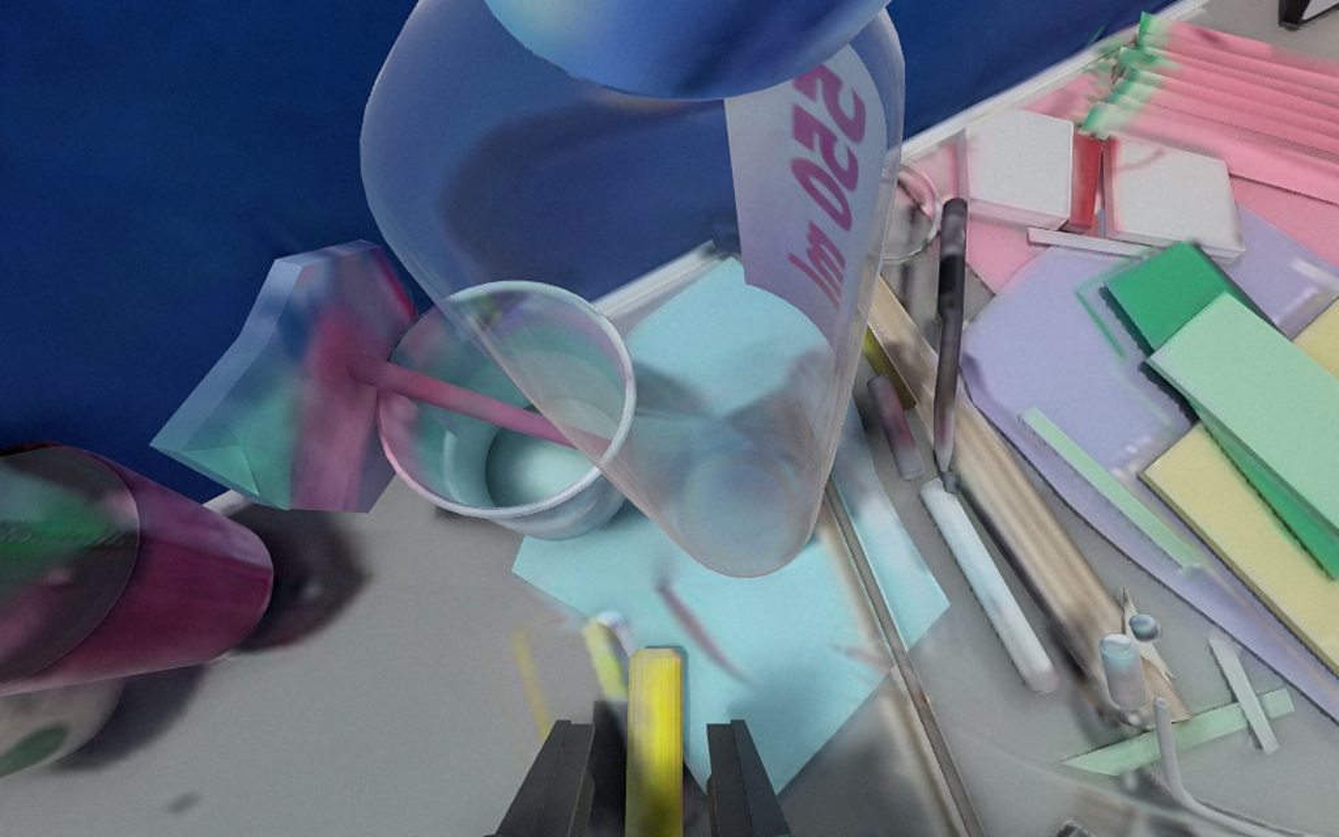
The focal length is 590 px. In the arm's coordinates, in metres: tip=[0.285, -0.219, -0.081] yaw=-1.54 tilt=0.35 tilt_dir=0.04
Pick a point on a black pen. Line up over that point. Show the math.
Black pen: at (955, 215)
Spot straight below the gripper: (651, 752)
Offset right in the image ≈ 0.139 m
Offset up in the image ≈ 0.220 m
Image right, in the arm's axes = (cos(yaw), sin(yaw)) = (cos(-1.54), sin(-1.54)) = (0.031, -1.000)
Image up, in the arm's axes = (-sin(yaw), cos(yaw)) = (1.000, 0.031)
Move = offset right * image right + offset up * image up = 0.139 * (0.031, -1.000) + 0.220 * (1.000, 0.031) = (0.224, -0.132) m
Target = tip + move = (0.285, -0.219) + (0.224, -0.132) = (0.509, -0.351) m
Distance to move = sqrt(0.224^2 + (-0.132)^2) = 0.260 m
Lined up before moving (within 0.02 m)? 0.260 >= 0.02, so no
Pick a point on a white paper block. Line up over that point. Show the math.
White paper block: at (1160, 194)
Spot straight below the gripper: (651, 752)
Offset right in the image ≈ 0.240 m
Offset up in the image ≈ 0.234 m
Image right, in the arm's axes = (cos(yaw), sin(yaw)) = (cos(-1.54), sin(-1.54)) = (0.031, -1.000)
Image up, in the arm's axes = (-sin(yaw), cos(yaw)) = (1.000, 0.031)
Move = offset right * image right + offset up * image up = 0.240 * (0.031, -1.000) + 0.234 * (1.000, 0.031) = (0.241, -0.233) m
Target = tip + move = (0.285, -0.219) + (0.241, -0.233) = (0.526, -0.452) m
Distance to move = sqrt(0.241^2 + (-0.233)^2) = 0.335 m
Lined up before moving (within 0.02 m)? 0.335 >= 0.02, so no
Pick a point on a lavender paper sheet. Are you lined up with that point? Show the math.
Lavender paper sheet: at (1075, 326)
Spot straight below the gripper: (651, 752)
Offset right in the image ≈ 0.188 m
Offset up in the image ≈ 0.166 m
Image right, in the arm's axes = (cos(yaw), sin(yaw)) = (cos(-1.54), sin(-1.54)) = (0.031, -1.000)
Image up, in the arm's axes = (-sin(yaw), cos(yaw)) = (1.000, 0.031)
Move = offset right * image right + offset up * image up = 0.188 * (0.031, -1.000) + 0.166 * (1.000, 0.031) = (0.172, -0.183) m
Target = tip + move = (0.285, -0.219) + (0.172, -0.183) = (0.457, -0.402) m
Distance to move = sqrt(0.172^2 + (-0.183)^2) = 0.251 m
Lined up (within 0.02 m)? 0.251 >= 0.02, so no
